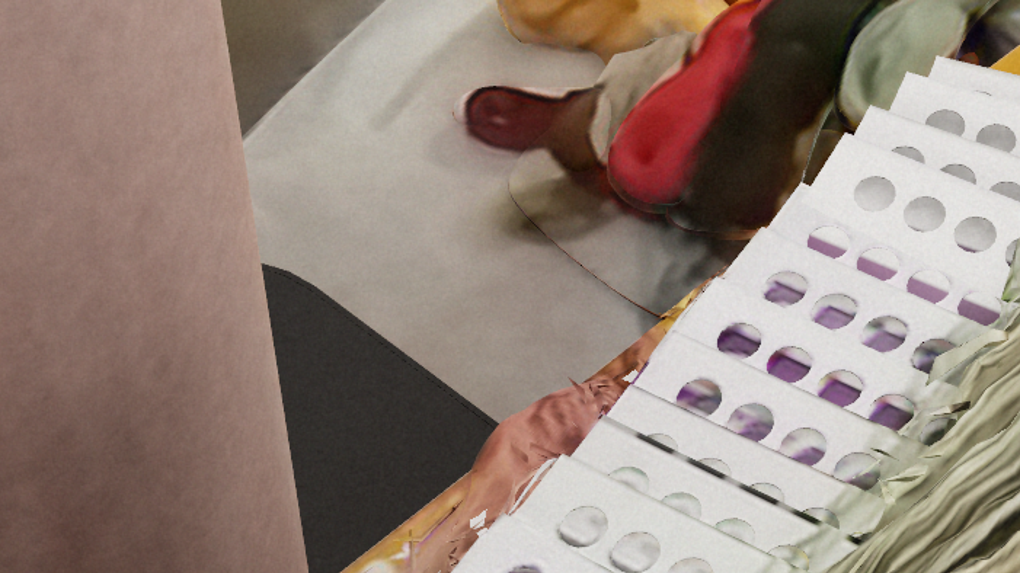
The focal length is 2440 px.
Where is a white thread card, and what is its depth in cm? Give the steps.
Pixel: (767, 461)
Edge pixels: (617, 402), (878, 522)
Apparent size = √((878 - 617)² + (522 - 402)²) = 287 px
Actual size ≈ 6.5 cm
Distance = focal length · actual size / apparent size = 2440 · 6.5 / 287 = 55.3 cm
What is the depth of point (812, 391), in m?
0.545
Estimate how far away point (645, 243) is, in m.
1.432
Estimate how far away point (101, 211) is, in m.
0.557
